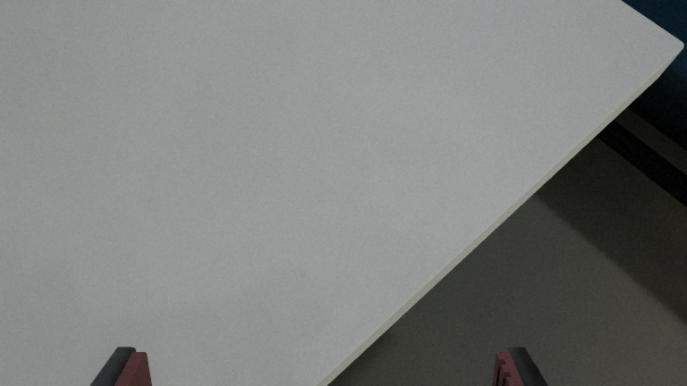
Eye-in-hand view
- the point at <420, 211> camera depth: 223 millimeters
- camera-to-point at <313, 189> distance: 227 millimeters
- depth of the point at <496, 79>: 252 millimeters
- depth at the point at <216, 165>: 232 millimeters
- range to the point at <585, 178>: 1073 millimeters
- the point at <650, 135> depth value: 1117 millimeters
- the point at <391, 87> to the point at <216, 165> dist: 86 millimeters
